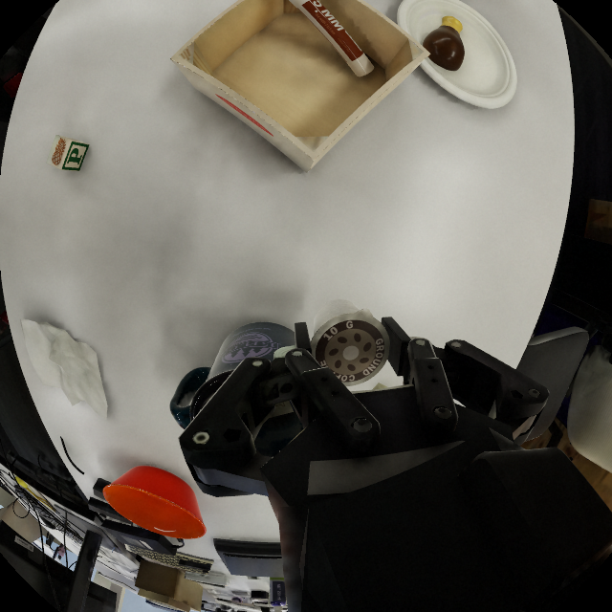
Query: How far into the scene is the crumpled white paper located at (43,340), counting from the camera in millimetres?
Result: That's 229 mm.
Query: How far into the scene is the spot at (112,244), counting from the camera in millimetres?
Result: That's 213 mm.
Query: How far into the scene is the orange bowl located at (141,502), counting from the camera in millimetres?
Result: That's 331 mm.
